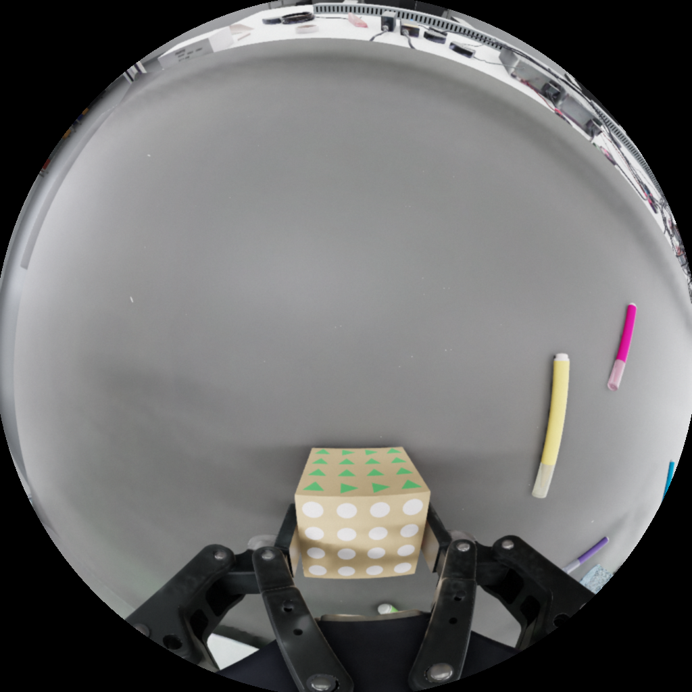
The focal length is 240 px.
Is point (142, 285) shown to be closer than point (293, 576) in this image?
No

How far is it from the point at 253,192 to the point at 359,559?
10.11 inches

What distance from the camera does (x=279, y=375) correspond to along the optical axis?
157 mm

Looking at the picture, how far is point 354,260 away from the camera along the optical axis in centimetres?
16.0

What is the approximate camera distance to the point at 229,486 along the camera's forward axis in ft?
0.50

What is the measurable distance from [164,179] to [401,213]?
247mm

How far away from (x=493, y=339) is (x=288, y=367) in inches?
5.88

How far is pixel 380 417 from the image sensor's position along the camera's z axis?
156 millimetres

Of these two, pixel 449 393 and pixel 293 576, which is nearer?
pixel 293 576

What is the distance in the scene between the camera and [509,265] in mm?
161

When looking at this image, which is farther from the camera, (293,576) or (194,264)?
(194,264)

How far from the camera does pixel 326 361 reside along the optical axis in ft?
0.52

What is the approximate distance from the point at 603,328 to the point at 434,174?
245mm

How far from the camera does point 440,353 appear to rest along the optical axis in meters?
0.16

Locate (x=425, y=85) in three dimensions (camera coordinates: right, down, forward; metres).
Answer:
(0.103, -0.338, 0.171)

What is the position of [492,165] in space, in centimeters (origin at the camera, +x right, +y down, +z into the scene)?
(14.7, -18.2, 16.5)

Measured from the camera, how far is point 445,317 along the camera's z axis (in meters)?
0.16
